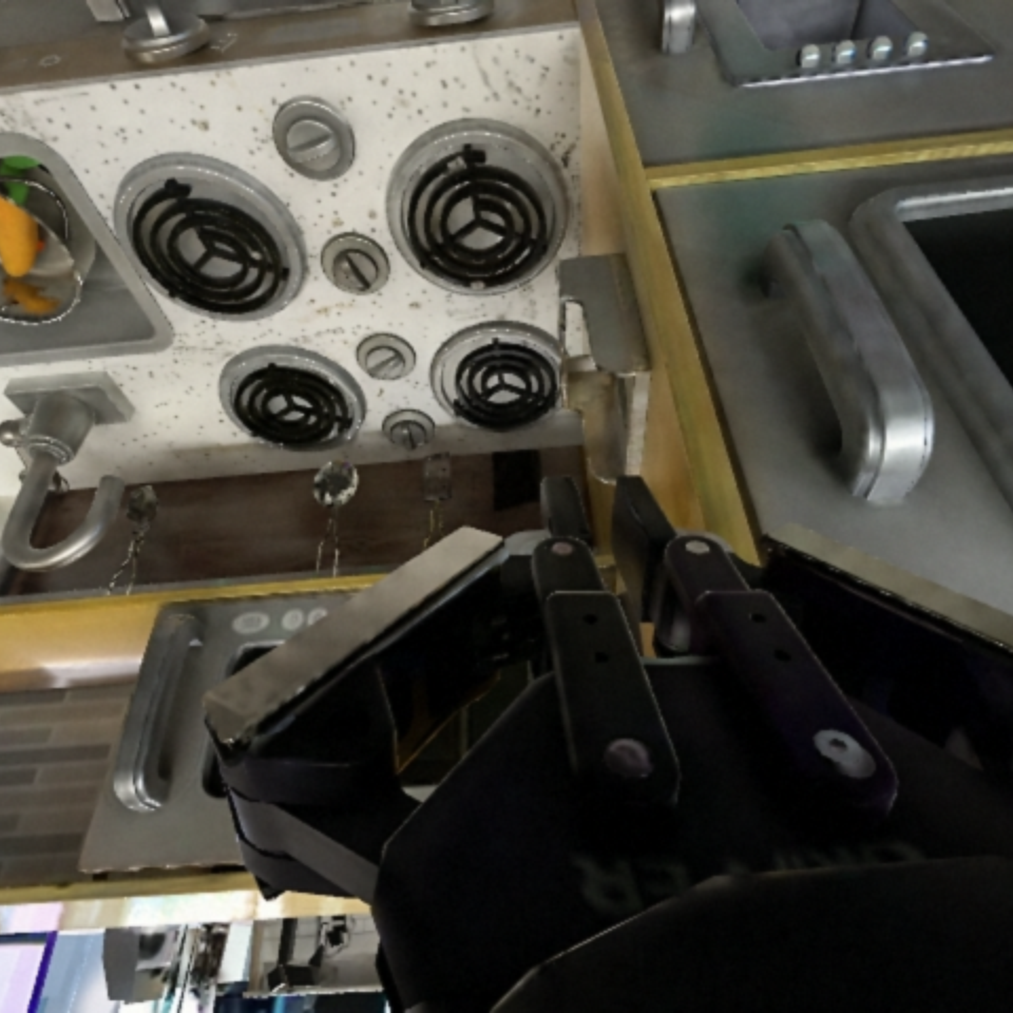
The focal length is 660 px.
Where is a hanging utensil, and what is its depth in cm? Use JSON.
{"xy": [440, 490], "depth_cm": 61.6}
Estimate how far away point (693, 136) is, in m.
0.322
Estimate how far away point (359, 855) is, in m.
0.078
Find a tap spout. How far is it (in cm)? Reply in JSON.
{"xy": [66, 553], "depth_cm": 50.5}
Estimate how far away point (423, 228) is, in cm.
49.4
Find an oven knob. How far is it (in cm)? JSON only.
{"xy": [148, 26], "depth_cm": 43.4}
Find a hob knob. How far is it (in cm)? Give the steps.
Pixel: (323, 144)
Endpoints: (287, 143), (341, 143)
Apparent span = 341 - 287 = 54 px
Real span ~ 3.7 cm
Depth = focal length * real span / apparent span = 660 * 3.7 / 54 = 45.2 cm
